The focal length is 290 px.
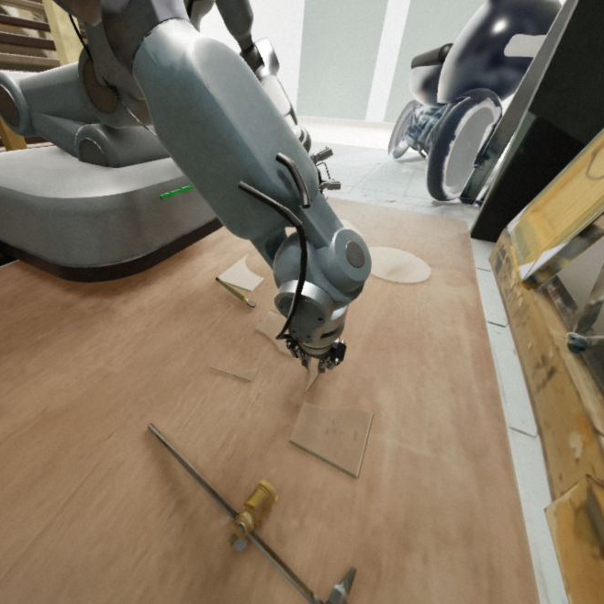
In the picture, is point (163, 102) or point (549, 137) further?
point (549, 137)

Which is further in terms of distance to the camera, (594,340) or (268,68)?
(268,68)

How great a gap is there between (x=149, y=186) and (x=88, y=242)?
183mm

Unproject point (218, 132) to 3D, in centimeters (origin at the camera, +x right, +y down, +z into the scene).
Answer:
(-7.3, -14.1, 20.9)

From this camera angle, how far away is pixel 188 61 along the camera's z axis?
188 millimetres

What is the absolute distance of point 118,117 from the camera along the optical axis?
0.52 metres

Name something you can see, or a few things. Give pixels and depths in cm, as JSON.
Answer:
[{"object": "clear glass offcut", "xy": [323, 441], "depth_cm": 46.2}, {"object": "clear glass circle", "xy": [417, 270], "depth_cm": 92.6}]

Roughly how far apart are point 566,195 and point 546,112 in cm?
37.0

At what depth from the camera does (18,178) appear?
512mm

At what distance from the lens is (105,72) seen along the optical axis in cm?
46.8

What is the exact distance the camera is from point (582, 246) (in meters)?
0.62

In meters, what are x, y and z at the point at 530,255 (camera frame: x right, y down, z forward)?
(0.514, -0.130, 0.750)

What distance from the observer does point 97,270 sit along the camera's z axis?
0.58 meters

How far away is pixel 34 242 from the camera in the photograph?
21.92 inches

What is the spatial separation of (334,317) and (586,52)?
116.0 cm

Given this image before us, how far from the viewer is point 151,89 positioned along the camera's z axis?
211 millimetres

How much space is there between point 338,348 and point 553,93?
109.2 cm

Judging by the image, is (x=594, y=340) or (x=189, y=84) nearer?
(x=189, y=84)
